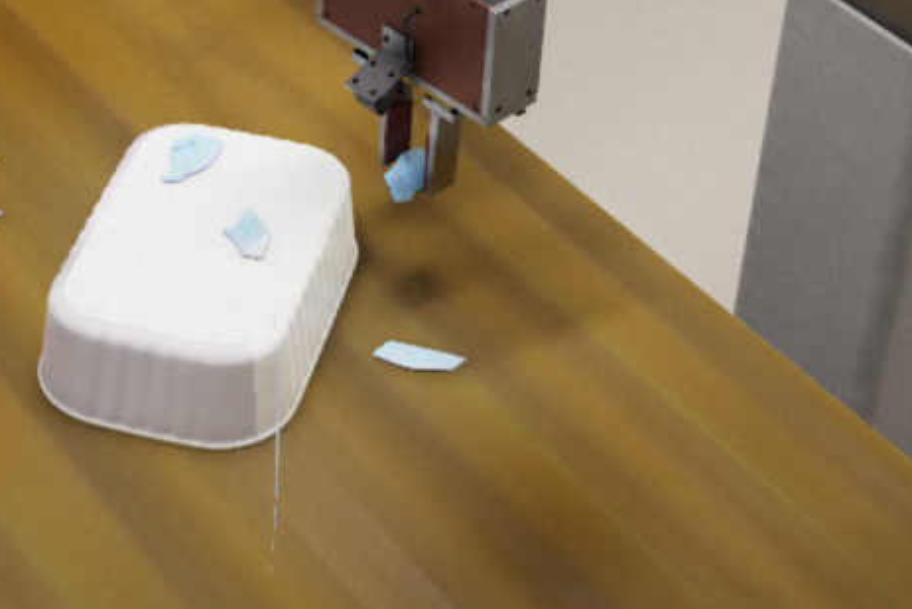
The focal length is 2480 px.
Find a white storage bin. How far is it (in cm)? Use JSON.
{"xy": [194, 355], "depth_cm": 146.1}
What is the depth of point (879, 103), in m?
1.636
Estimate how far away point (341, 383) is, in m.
1.534
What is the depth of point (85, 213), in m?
1.675
